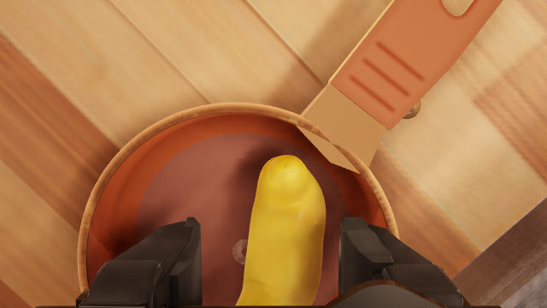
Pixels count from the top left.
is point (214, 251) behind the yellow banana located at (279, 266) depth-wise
Yes

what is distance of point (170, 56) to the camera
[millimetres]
165 mm

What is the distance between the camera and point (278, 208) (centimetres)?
15.0 cm

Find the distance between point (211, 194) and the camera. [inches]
6.7 in

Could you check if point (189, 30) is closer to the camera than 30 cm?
Yes

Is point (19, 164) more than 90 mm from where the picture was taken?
Yes

